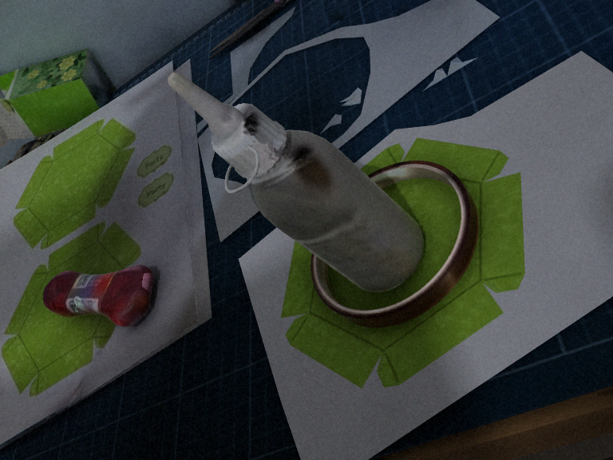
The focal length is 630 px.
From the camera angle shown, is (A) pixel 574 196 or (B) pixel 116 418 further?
(B) pixel 116 418

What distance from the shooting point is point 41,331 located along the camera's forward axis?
467mm

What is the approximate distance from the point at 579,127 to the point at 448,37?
118 mm

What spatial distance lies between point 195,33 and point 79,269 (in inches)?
10.35

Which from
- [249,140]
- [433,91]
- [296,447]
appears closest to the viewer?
[249,140]

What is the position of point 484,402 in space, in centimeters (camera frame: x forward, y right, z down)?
(24.5, 6.8, 6.7)

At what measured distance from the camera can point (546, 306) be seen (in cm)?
24.7

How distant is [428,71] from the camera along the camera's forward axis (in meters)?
0.367

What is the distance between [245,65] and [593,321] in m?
0.356

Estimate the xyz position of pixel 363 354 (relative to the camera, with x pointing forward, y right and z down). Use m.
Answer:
(0.288, 0.026, 0.057)

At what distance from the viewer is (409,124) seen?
355 millimetres

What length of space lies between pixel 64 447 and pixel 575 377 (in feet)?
1.002

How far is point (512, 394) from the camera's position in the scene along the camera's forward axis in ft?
0.787

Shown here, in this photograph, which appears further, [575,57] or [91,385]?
[91,385]

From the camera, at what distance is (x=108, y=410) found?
38.3 cm

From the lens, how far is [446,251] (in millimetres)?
290

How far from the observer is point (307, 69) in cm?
45.2
